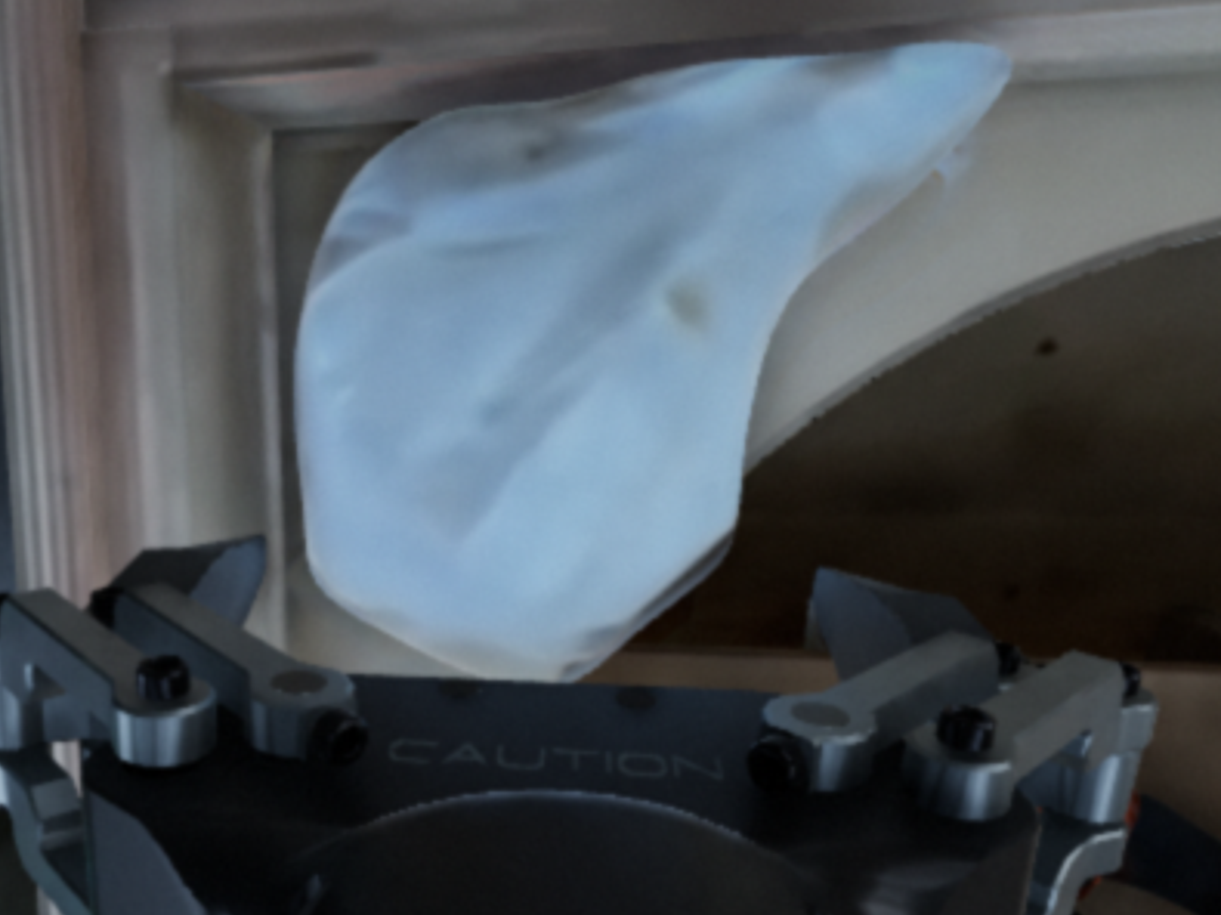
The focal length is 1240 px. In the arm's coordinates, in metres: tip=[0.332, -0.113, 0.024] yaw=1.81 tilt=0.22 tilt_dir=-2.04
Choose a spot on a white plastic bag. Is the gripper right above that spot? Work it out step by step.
White plastic bag: at (551, 245)
Where the gripper would land: (551, 536)
Error right in the picture ≈ -0.002 m
Error up in the picture ≈ 0.056 m
Picture right, in the arm's axes = (cos(yaw), sin(yaw)) = (cos(1.81), sin(1.81)) = (-0.237, 0.972)
Picture up, in the arm's axes = (-sin(yaw), cos(yaw)) = (-0.972, -0.237)
Move = error right · picture right + error up · picture up = -0.002 · (-0.237, 0.972) + 0.056 · (-0.972, -0.237) = (-0.054, -0.015) m
New position = tip + move = (0.332, -0.113) + (-0.054, -0.015) = (0.278, -0.128) m
Length of the move = √((-0.054)² + (-0.015)²) = 0.056 m
Lined up (within 0.02 m)? 0.056 ≥ 0.02, so no
